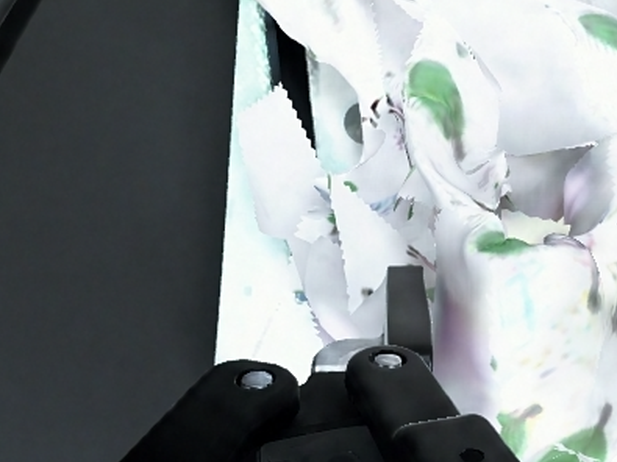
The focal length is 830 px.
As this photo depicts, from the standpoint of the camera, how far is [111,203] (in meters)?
0.282

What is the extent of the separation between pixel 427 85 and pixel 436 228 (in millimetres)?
30

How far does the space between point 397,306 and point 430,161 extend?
2.7 cm

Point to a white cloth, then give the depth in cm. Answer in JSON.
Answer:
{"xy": [514, 142], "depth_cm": 20.3}

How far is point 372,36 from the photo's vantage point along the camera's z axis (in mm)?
205

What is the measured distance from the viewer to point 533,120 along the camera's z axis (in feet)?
0.654

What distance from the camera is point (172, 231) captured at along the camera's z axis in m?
0.284

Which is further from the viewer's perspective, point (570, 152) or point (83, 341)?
point (83, 341)

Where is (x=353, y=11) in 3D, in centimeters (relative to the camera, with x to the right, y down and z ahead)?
(1.1, -5.5, 20.5)

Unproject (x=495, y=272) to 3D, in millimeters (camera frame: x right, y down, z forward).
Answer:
(31, 7, 134)

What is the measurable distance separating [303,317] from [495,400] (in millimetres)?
130

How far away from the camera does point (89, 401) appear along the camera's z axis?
31.0 centimetres

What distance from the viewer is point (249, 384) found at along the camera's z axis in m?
0.115

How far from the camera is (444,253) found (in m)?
0.148

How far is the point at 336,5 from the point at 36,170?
126 millimetres

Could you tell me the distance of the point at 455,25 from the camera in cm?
22.0
